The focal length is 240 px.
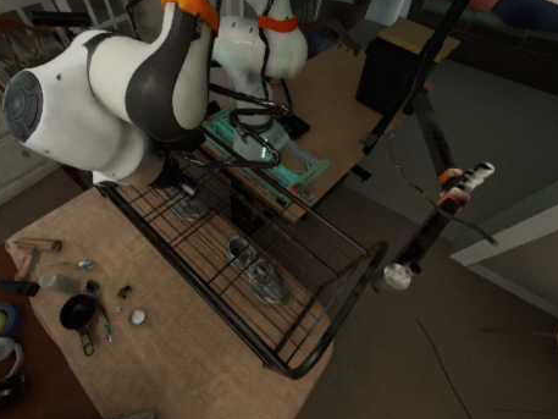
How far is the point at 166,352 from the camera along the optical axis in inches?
24.75

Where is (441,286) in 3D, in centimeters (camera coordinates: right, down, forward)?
(105.9, 51.6, 170.5)

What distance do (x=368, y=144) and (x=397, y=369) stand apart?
1299mm

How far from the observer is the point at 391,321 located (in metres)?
1.528

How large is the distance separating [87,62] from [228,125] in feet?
2.403

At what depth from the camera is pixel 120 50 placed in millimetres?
247

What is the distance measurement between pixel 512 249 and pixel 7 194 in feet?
10.845

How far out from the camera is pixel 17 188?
1567 mm

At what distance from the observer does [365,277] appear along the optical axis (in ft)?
1.331

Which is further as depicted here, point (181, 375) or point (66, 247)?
point (66, 247)

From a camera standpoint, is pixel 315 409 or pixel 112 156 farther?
pixel 315 409

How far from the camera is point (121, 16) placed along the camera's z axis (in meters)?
1.638

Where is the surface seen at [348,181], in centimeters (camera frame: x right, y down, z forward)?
(55.7, -23.3, 208.3)

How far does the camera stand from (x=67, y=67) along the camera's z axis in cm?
24.0

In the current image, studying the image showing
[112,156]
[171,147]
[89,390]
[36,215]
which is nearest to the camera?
[112,156]

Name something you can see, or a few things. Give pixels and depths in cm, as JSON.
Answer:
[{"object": "black shoe rack", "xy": [307, 365], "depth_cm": 33.1}, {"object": "black utensil", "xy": [79, 313], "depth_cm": 63.3}]

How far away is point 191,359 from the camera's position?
24.82 inches

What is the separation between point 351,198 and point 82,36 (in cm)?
190.3
